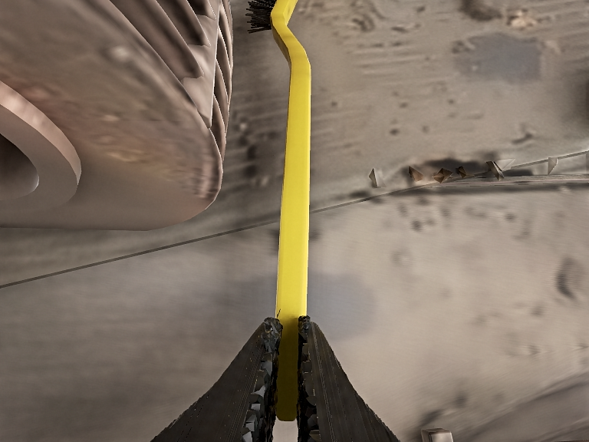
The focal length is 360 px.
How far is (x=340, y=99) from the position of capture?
0.154 m

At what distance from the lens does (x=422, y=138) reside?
0.148 metres

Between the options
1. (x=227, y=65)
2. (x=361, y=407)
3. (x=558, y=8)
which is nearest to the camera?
(x=361, y=407)

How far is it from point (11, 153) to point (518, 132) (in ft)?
0.599

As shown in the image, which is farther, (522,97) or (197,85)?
(522,97)

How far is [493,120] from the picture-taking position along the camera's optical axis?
15.1 centimetres

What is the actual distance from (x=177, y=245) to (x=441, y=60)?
0.141 meters

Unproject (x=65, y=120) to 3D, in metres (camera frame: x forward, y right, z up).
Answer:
(0.071, -0.045, 0.020)

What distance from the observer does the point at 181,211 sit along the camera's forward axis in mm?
113

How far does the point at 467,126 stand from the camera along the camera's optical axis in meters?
0.150

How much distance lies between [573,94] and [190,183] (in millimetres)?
169

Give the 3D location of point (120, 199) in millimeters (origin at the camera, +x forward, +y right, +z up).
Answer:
(106, -51, 6)

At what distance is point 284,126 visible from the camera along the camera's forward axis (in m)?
0.148

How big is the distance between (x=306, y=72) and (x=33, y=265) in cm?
11.8

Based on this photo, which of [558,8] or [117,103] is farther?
[558,8]

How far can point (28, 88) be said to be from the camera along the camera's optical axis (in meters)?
0.063

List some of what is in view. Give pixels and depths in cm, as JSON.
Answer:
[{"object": "yellow handled wire brush", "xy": [298, 112], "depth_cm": 12.2}]

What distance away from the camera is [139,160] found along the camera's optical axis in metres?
0.085
